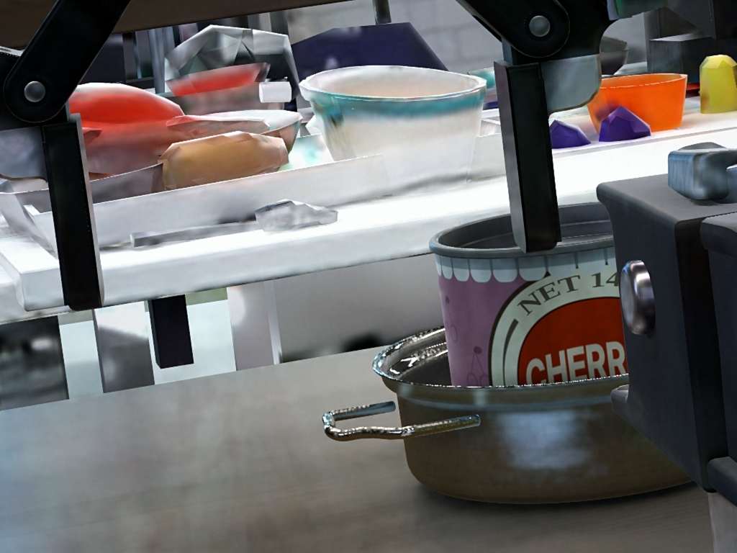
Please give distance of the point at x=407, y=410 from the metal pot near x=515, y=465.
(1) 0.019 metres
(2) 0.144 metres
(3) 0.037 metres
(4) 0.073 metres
3

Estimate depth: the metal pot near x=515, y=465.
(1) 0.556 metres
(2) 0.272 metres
1

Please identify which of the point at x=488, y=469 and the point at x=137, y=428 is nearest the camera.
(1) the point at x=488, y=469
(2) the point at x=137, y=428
1

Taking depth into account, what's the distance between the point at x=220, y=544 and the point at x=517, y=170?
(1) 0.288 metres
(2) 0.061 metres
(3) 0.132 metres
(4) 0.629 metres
3

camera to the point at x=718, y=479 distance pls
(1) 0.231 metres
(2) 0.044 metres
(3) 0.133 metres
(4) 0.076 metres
1

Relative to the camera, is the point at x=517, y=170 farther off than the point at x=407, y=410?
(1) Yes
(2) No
2

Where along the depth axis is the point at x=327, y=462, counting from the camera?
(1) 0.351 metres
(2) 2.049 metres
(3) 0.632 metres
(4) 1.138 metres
3

